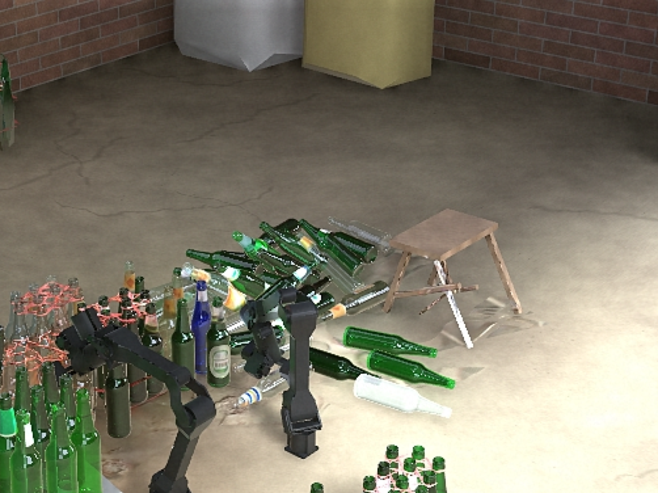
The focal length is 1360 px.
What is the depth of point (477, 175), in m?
5.047
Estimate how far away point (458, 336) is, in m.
3.936
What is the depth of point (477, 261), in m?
4.381
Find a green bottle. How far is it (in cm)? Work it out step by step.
Pixel: (362, 336)
Opposite edges: (343, 335), (437, 353)
Size in pixels = √((437 - 343)² + (353 - 335)²) = 96 px
Actual size ≈ 26.8 cm
Depth = focal length · actual size / size in pixels = 1360 · 26.8 / 96 = 379.7 cm
